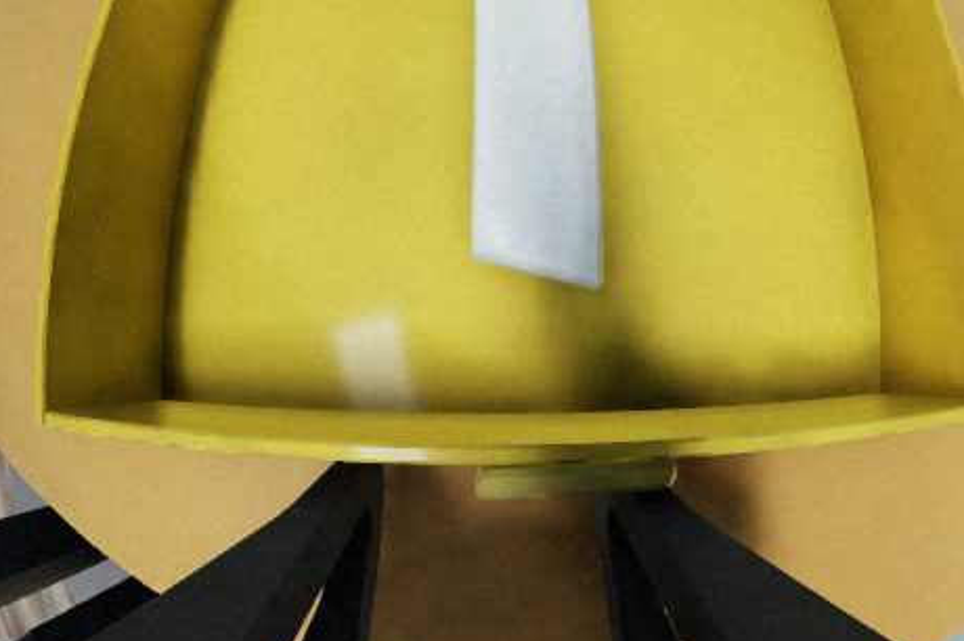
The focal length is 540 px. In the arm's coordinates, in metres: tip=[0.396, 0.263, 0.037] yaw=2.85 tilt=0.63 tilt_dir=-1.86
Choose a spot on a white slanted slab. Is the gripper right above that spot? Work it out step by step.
White slanted slab: at (554, 103)
Going straight down, the gripper lands at: (489, 448)
Error right in the picture ~ 0.015 m
Error up in the picture ~ 0.080 m
Picture right, in the arm's axes = (cos(yaw), sin(yaw)) = (cos(2.85), sin(2.85)) = (-0.958, 0.287)
Picture up, in the arm's axes = (-sin(yaw), cos(yaw)) = (-0.287, -0.958)
Move = error right * picture right + error up * picture up = 0.015 * (-0.958, 0.287) + 0.080 * (-0.287, -0.958) = (-0.037, -0.072) m
Goal = tip + move = (0.396, 0.263) + (-0.037, -0.072) = (0.359, 0.191) m
Length of the move = sqrt((-0.037)**2 + (-0.072)**2) = 0.081 m
Lined up (within 0.02 m)? 0.081 >= 0.02, so no
